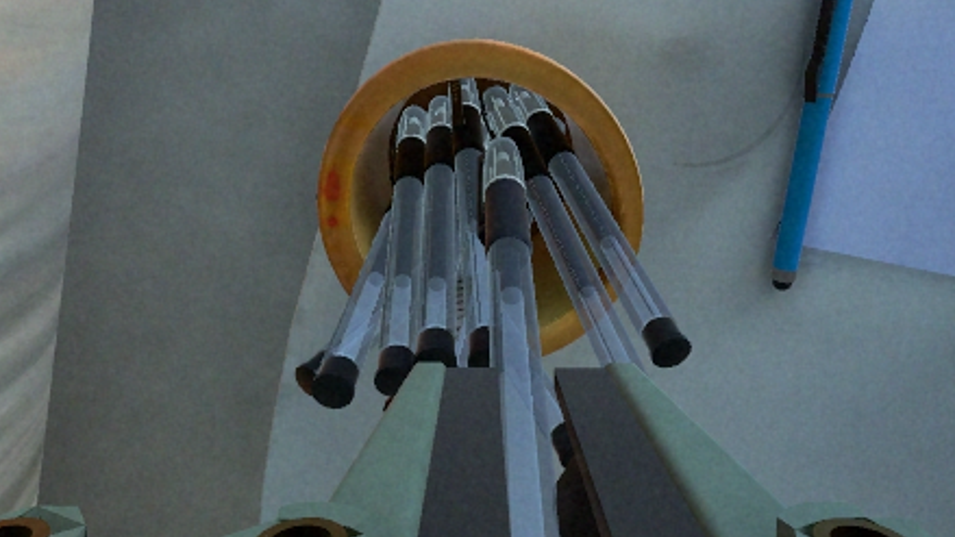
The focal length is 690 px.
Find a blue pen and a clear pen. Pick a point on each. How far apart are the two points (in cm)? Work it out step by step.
Blue pen: pixel (801, 181), depth ≈ 30.6 cm
Clear pen: pixel (542, 190), depth ≈ 21.5 cm
Difference in the image plane ≈ 12.3 cm
Depth difference = 30.6 − 21.5 = 9.1 cm
Straight-line distance = √(difference in the image plane² + depth difference²) = √(12.3² + 9.1²) = 15.3 cm
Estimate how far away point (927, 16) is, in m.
0.29
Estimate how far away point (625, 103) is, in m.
0.30
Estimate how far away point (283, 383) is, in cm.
33.9
